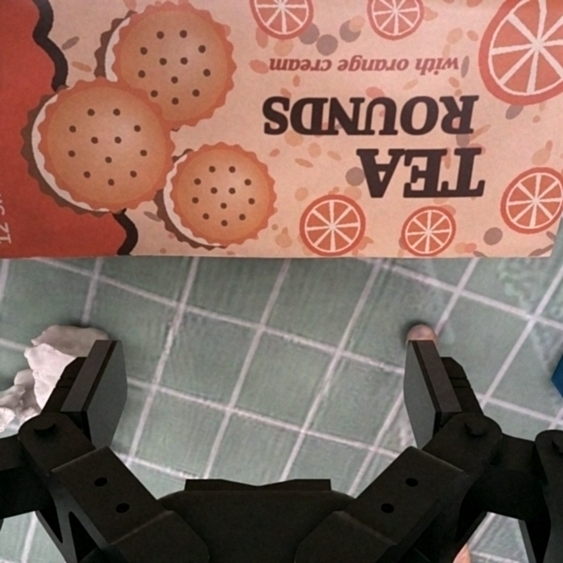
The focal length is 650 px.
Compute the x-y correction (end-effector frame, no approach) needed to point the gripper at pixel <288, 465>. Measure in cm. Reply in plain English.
Approximately 0.8 centimeters to the right and 12.0 centimeters down.
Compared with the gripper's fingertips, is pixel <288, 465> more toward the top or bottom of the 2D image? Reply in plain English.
Pixel <288, 465> is nearer the bottom of the 2D image than the gripper's fingertips.
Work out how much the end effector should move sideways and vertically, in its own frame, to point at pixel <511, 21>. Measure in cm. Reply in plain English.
In the gripper's own frame, pointing the fingers straight at pixel <511, 21> calls for a shift of 7.2 centimeters to the right and 9.4 centimeters up.
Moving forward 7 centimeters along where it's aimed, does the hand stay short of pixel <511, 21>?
no
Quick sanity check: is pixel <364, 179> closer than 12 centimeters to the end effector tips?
yes
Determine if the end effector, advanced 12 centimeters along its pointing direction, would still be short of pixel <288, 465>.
no
